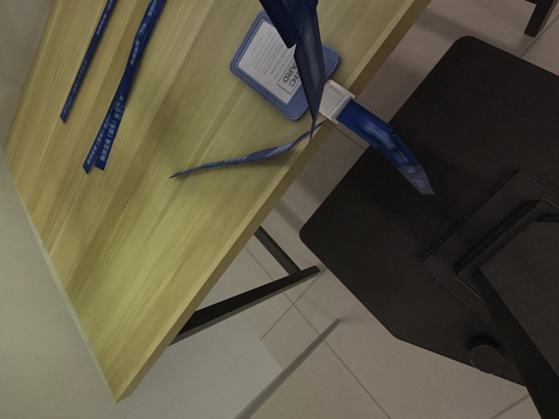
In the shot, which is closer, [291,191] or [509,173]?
[509,173]

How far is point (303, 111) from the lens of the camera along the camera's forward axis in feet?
0.846

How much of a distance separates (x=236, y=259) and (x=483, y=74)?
3.324 ft

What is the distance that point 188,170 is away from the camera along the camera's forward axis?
13.06 inches

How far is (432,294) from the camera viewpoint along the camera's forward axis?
23.59 inches

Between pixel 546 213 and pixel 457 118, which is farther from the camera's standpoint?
pixel 457 118

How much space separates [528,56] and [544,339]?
0.902 m

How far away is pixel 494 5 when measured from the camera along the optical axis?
0.796 m

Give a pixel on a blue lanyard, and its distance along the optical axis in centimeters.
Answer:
[290,18], 8.1 centimeters

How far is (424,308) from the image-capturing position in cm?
60.6

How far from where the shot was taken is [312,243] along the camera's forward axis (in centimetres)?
73.8

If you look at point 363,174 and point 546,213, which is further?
point 363,174

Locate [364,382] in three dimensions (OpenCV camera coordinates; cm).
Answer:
(28.5, 57.8, 94.8)

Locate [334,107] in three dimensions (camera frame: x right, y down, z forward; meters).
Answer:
(0.047, -0.086, 0.240)

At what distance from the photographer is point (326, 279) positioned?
102.4cm

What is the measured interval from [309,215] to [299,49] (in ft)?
3.227

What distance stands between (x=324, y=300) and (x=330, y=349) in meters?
0.171

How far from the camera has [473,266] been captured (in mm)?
474
